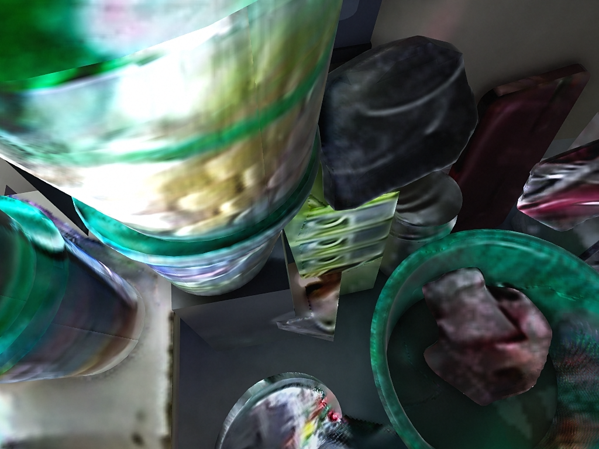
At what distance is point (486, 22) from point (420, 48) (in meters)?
0.11

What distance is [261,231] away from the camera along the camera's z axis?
201 mm

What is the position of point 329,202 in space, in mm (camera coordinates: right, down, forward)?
(22, -16, 309)

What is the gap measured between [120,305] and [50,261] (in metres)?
0.09

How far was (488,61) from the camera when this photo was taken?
0.36m

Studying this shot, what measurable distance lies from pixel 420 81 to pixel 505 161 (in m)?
0.21

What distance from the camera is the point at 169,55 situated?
3.04 inches

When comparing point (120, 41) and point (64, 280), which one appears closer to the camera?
point (120, 41)

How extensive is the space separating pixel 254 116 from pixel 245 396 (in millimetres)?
297

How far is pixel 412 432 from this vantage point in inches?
13.13

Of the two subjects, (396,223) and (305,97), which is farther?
(396,223)

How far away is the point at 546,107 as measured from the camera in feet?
1.26

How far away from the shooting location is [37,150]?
0.330 ft

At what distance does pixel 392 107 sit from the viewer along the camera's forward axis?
0.27 m

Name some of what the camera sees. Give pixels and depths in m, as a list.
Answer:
- black container [398,131]: 0.277 m
- shiny packet [564,178]: 0.330 m

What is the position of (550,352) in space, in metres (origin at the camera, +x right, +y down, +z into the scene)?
(0.265, 0.135, 0.451)

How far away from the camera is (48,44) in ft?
0.20

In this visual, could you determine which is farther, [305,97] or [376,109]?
[376,109]
